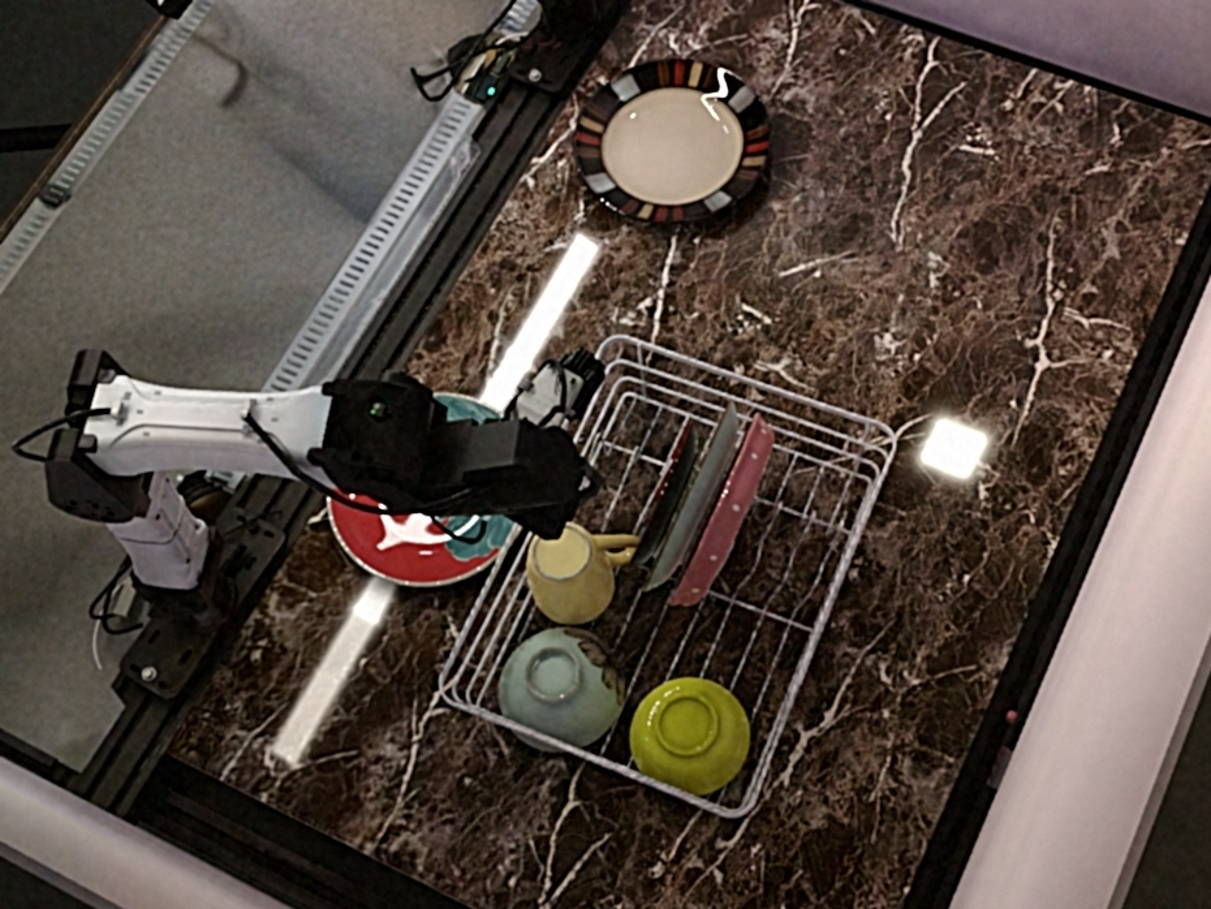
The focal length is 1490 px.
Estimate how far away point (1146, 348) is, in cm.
158.1
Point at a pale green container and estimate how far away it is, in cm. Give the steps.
Position in the image: (569, 698)
Edges: (508, 659), (620, 706)
Size in pixels = √((620 - 508)² + (706 - 659)²) = 121 px
Actual size ≈ 11.6 cm
Depth = focal length × actual size / size in pixels = 1490 × 11.6 / 121 = 142.8 cm
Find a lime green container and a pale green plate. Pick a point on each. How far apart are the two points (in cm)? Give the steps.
Lime green container: at (692, 732), depth ≈ 135.6 cm
Pale green plate: at (684, 525), depth ≈ 132.3 cm
Difference in the image plane ≈ 19.0 cm
Depth difference = 135.6 - 132.3 = 3.3 cm
Straight-line distance = √(difference in the image plane² + depth difference²) = √(19.0² + 3.3²) = 19.3 cm
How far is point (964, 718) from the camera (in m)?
1.418
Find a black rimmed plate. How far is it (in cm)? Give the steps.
Position in the image: (690, 133)
Edges: (572, 141), (772, 141)
Size in pixels = 772 - 572 = 200 px
Actual size ≈ 22.4 cm
Depth = focal length × actual size / size in pixels = 1490 × 22.4 / 200 = 166.9 cm
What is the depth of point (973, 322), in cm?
158.2
